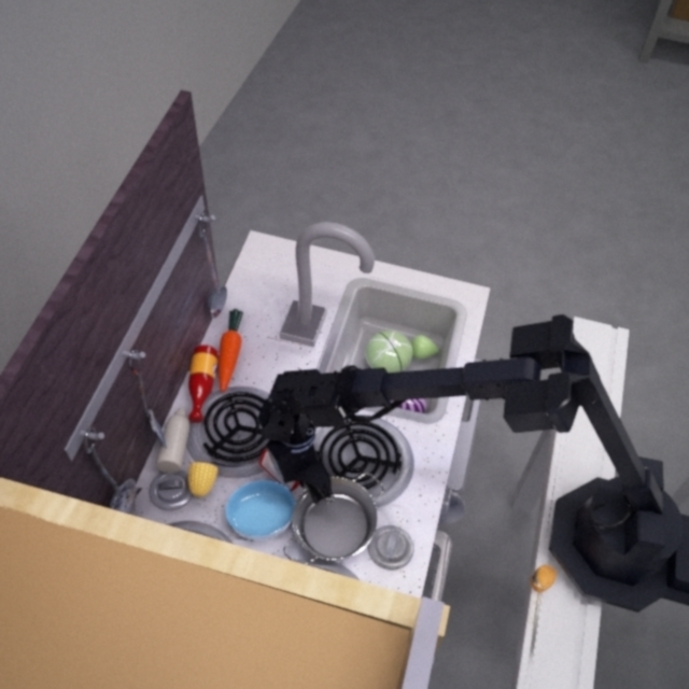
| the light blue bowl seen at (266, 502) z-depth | 0.97 m |
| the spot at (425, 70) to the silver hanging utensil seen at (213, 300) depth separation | 1.31 m |
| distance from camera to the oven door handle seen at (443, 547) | 1.08 m |
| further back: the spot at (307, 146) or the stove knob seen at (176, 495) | the spot at (307, 146) |
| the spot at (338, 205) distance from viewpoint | 2.05 m |
